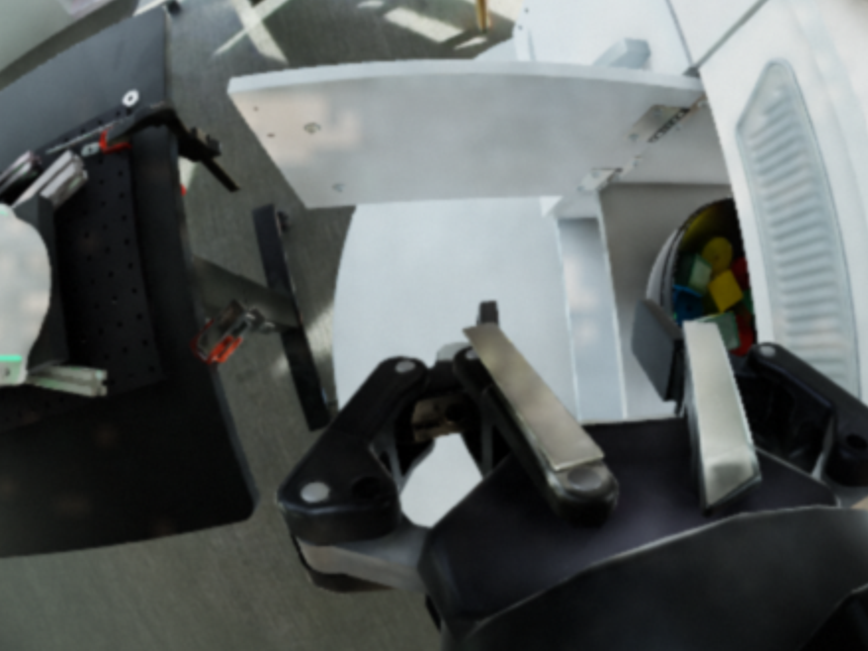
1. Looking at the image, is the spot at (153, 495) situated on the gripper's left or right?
The spot at (153, 495)? left.
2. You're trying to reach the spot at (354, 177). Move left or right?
left
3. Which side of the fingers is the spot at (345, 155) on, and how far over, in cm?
I'd say 11.5 centimeters left.
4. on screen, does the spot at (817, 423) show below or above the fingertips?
In the picture, the spot at (817, 423) is below the fingertips.
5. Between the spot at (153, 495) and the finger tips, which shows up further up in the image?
In the image, the finger tips appear further up.
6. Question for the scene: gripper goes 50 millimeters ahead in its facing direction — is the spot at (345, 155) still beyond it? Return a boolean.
true
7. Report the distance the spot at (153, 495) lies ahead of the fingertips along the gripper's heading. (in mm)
Still 93 millimeters.
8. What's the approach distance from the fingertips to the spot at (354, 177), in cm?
About 15.3 centimeters, forward only.
